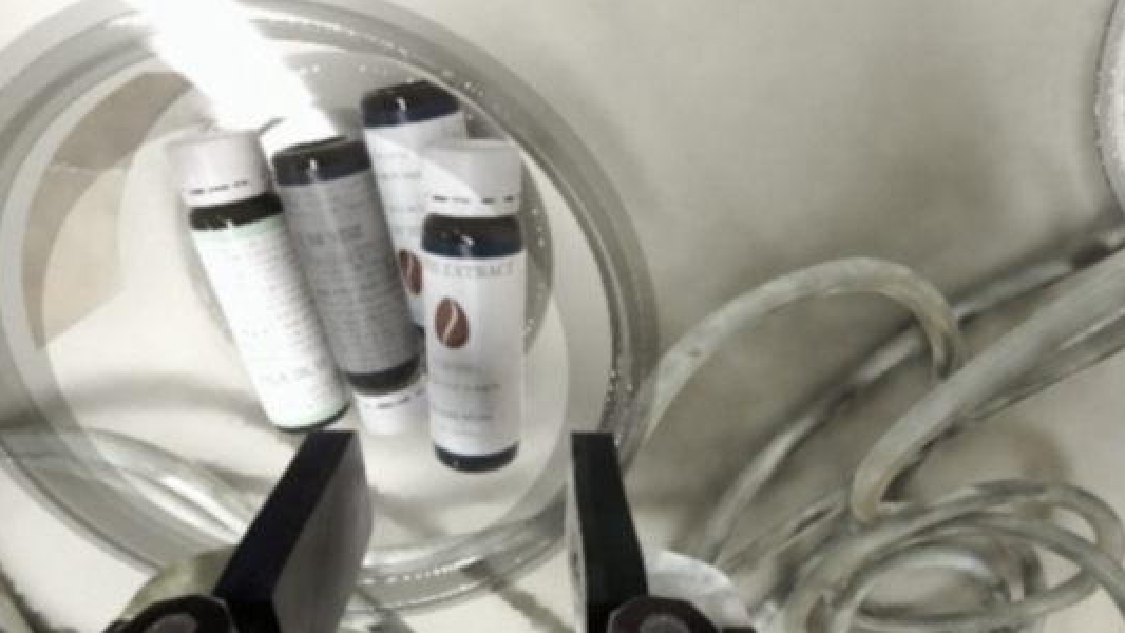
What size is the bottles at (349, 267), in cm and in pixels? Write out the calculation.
True span: about 6.6 cm
Endpoints: (314, 139), (384, 392)
Span in the image = sqrt((384 - 314)^2 + (392 - 139)^2) = 263 px
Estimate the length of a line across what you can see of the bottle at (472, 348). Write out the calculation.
True span: about 6.3 cm
Endpoints: (472, 217), (472, 472)
Span in the image = 472 - 217 = 255 px
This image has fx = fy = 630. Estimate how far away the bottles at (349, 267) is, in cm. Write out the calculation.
Distance = focal length * true span / span in the image = 630 * 6.6 / 263 = 15.8 cm
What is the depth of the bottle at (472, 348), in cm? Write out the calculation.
Distance = focal length * true span / span in the image = 630 * 6.3 / 255 = 15.6 cm
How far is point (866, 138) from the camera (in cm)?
18.2
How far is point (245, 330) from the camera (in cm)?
16.1
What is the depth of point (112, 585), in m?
0.23
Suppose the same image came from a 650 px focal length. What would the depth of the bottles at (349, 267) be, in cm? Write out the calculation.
Distance = focal length * true span / span in the image = 650 * 6.6 / 263 = 16.3 cm
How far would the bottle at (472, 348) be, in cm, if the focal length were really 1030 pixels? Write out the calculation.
Distance = focal length * true span / span in the image = 1030 * 6.3 / 255 = 25.4 cm
